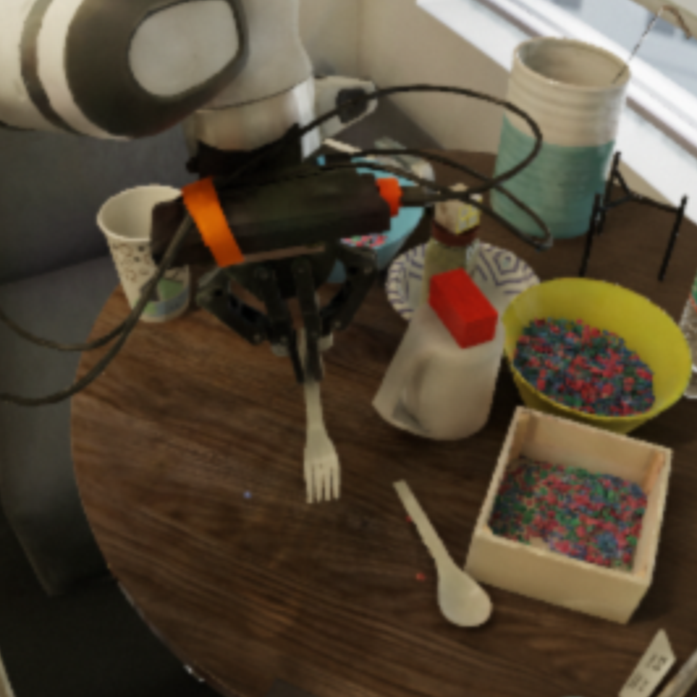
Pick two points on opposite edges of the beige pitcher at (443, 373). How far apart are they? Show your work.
Actual size: about 9.1 cm
Edge pixels: (390, 362), (495, 384)
Size in pixels = sqrt((495 - 390)^2 + (384 - 362)^2) = 107 px
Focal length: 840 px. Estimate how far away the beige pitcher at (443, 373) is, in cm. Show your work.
Distance from the camera = focal length * actual size / size in pixels = 840 * 9.1 / 107 = 71.4 cm
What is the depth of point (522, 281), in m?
0.82
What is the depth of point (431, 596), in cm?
61.3
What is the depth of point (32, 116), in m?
0.43
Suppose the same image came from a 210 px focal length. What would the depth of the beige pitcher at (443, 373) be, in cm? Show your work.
Distance from the camera = focal length * actual size / size in pixels = 210 * 9.1 / 107 = 17.9 cm
